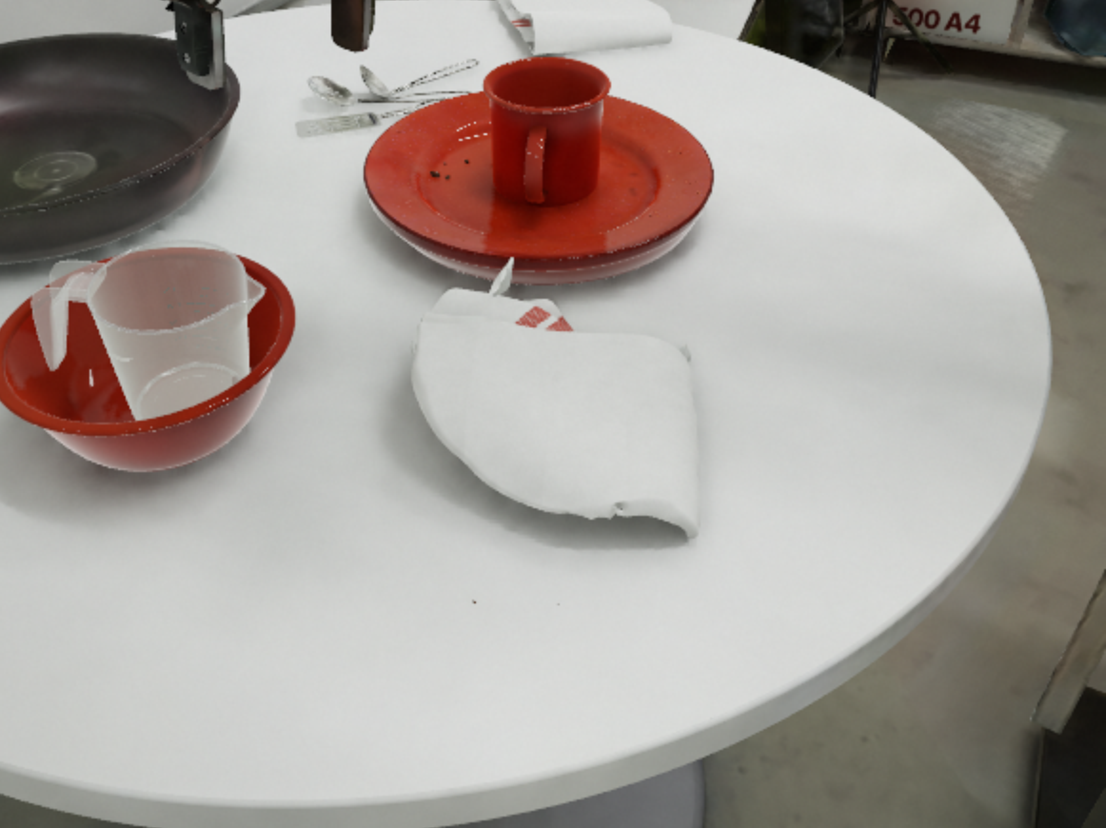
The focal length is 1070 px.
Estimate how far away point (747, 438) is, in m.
0.603
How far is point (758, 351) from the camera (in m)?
0.667
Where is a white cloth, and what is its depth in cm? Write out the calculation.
Location: (488, 393)
Edges: (415, 329), (700, 471)
Span in pixels = √((700 - 415)² + (471 - 329)²) = 318 px
Real span ≈ 17.3 cm
Distance = focal length · real span / span in pixels = 1070 · 17.3 / 318 = 58.2 cm
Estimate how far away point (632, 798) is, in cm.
117.2
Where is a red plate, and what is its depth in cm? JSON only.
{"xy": [663, 172], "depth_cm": 80.6}
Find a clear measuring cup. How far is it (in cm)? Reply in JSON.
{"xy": [164, 309], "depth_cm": 62.8}
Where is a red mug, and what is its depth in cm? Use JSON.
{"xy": [553, 115], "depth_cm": 73.7}
